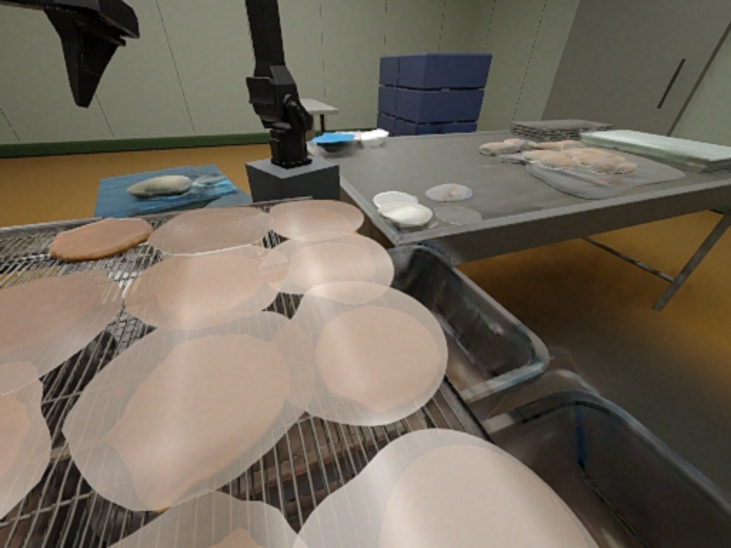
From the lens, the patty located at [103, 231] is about 13 in away.
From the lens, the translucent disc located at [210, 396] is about 7 in away.
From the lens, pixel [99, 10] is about 10 in away.
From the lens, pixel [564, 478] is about 16 in away.
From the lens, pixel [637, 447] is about 13 in away.
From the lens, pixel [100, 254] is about 12 in away.
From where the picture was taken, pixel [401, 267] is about 26 in away.
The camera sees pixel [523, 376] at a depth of 15 in.
